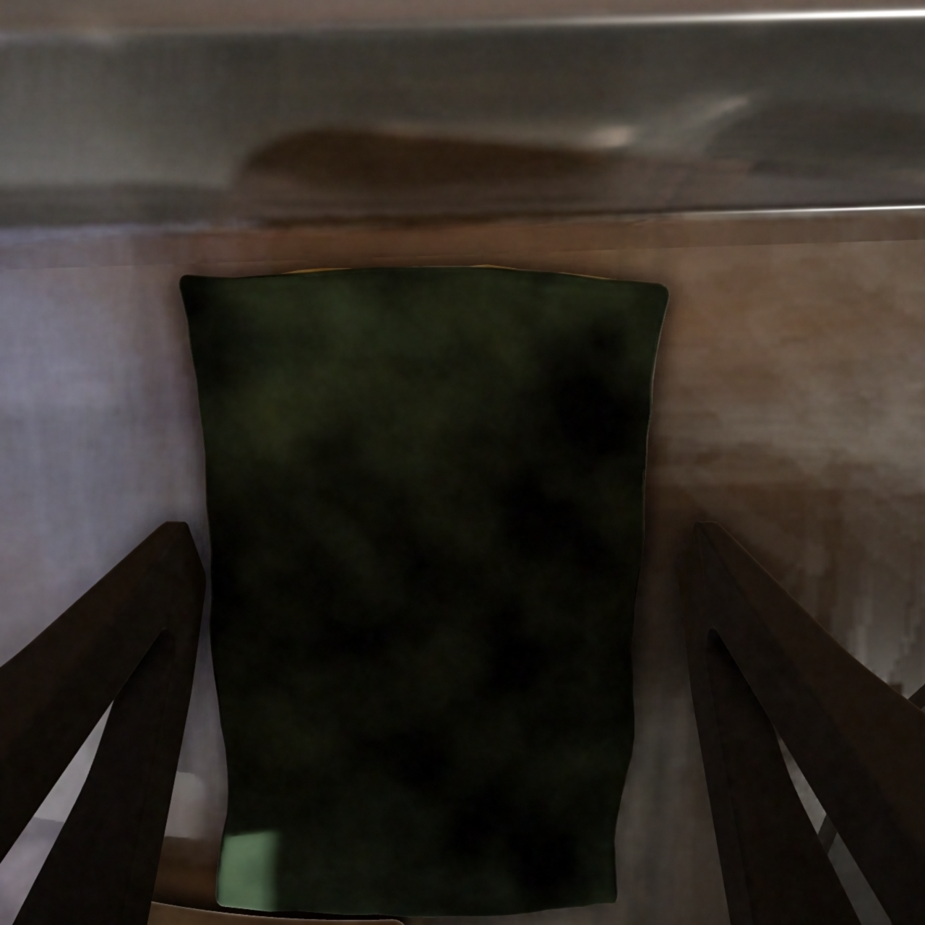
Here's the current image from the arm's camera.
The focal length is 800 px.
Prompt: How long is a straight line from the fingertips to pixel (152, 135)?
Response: About 7.1 cm from pixel (152, 135).

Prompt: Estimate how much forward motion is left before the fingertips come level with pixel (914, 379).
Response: Still 2.7 cm.

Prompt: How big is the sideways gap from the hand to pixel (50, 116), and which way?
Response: Roughly 5.2 cm to the left.

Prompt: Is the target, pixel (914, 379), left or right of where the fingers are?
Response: Going by the photo, right.

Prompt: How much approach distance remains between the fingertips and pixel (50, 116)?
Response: 3.2 cm or so.

